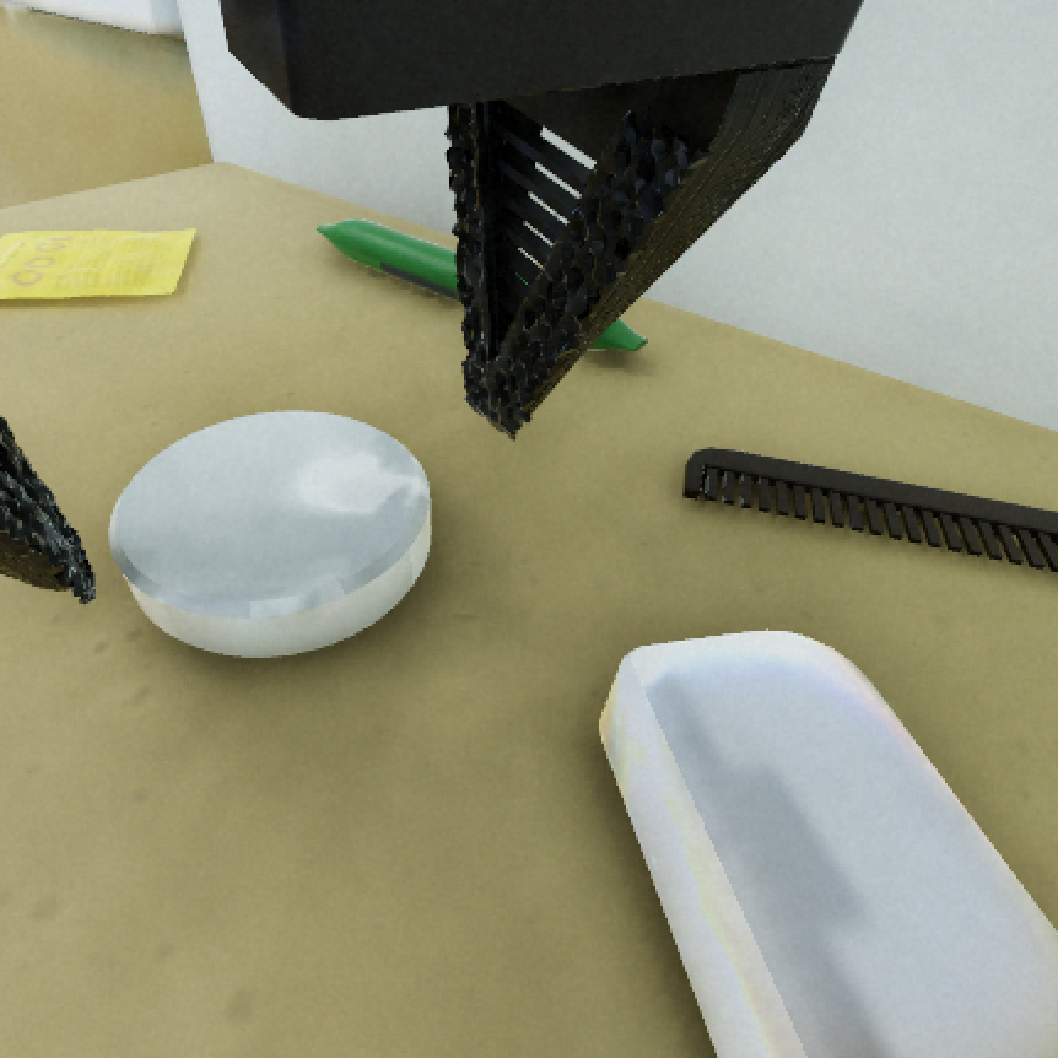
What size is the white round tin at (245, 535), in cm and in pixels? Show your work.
True span ≈ 6.0 cm
Endpoints: (111, 535), (429, 535)
Apparent span = 429 - 111 = 318 px
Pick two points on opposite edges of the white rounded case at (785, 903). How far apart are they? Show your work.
True span ≈ 3.9 cm
Endpoints: (677, 943), (982, 832)
Apparent span = √((982 - 677)² + (943 - 832)²) = 325 px
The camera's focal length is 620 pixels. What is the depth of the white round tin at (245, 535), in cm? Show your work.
Depth = focal length · true span / apparent span = 620 · 6.0 / 318 = 11.7 cm
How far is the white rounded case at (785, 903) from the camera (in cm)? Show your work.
Depth = focal length · true span / apparent span = 620 · 3.9 / 325 = 7.4 cm
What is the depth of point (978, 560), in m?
0.143
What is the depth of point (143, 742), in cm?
10.5
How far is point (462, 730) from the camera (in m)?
0.109
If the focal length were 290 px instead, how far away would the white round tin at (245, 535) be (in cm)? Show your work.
Depth = focal length · true span / apparent span = 290 · 6.0 / 318 = 5.5 cm
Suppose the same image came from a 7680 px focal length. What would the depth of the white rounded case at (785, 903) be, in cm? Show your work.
Depth = focal length · true span / apparent span = 7680 · 3.9 / 325 = 92.2 cm
